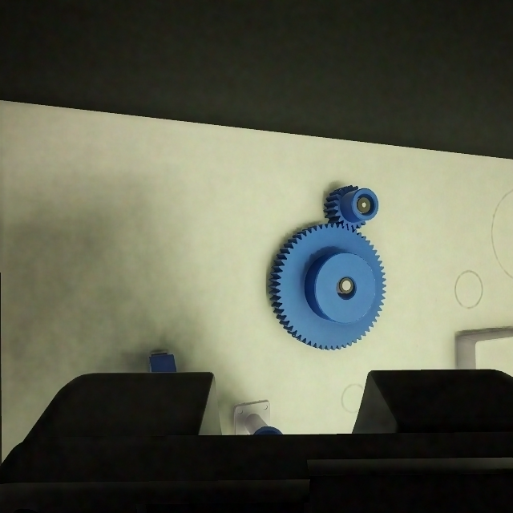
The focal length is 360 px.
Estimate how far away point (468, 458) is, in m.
0.035
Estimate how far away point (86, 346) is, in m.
0.148
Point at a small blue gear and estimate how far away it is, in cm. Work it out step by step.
Position in the image: (346, 199)
Edge pixels: (328, 201), (376, 213)
Span in the image = √((376 - 328)² + (213 - 201)²) = 49 px
Actual span ≈ 2.4 cm
Depth = focal length × actual span / span in the image = 360 × 2.4 / 49 = 17.6 cm
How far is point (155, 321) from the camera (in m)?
0.157
